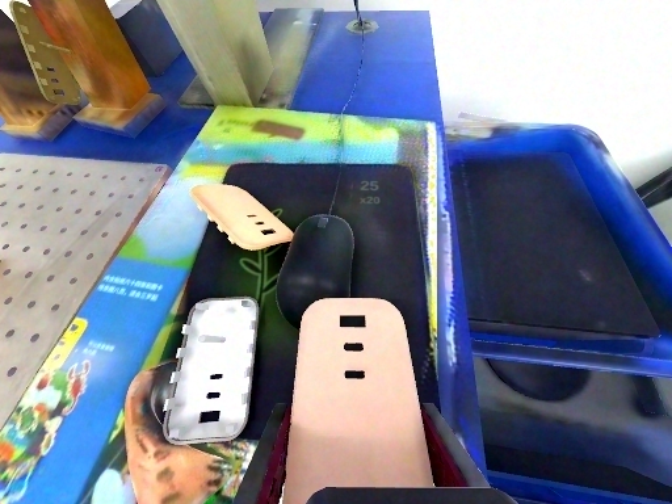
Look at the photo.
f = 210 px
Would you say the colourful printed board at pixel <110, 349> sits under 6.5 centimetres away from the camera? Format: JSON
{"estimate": false}

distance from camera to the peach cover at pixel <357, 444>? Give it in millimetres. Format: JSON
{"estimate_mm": 75}

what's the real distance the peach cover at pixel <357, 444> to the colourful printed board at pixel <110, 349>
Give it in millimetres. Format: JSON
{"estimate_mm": 199}

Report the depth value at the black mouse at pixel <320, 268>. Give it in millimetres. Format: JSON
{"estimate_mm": 139}

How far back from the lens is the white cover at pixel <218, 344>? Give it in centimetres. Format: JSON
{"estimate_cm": 15.3}

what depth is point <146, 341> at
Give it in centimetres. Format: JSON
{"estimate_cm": 15.9}

